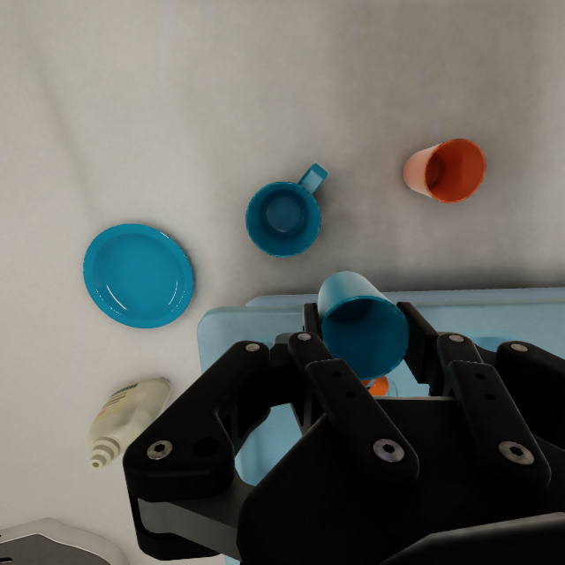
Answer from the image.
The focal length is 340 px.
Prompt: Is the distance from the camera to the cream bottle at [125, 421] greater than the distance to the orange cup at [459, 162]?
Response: yes

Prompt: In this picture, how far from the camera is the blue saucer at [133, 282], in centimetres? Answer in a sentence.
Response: The camera sees the blue saucer at [133, 282] at a depth of 30.9 cm.

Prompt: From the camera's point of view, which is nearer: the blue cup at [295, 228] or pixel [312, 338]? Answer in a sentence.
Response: In the comparison between the blue cup at [295, 228] and pixel [312, 338], the closer to the camera is pixel [312, 338].

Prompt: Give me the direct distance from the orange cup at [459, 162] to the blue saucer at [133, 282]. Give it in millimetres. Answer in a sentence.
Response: As the crow flies, the orange cup at [459, 162] to the blue saucer at [133, 282] is 286 mm.

